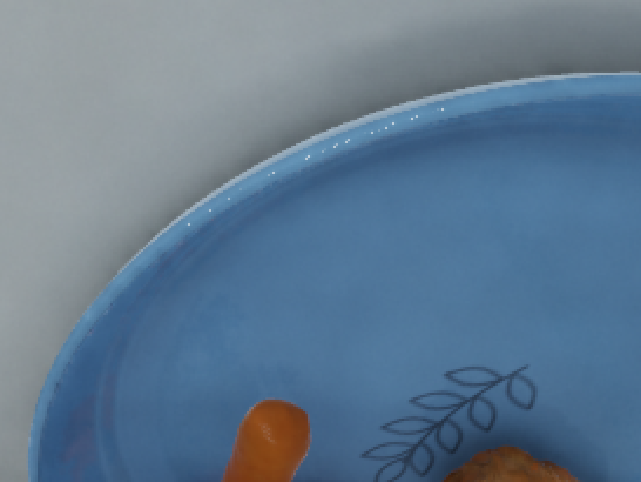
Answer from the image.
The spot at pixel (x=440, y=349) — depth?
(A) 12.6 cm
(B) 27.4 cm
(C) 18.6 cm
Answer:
C
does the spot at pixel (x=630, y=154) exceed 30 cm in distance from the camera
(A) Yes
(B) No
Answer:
B
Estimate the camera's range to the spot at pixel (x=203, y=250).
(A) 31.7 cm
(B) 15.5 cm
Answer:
B
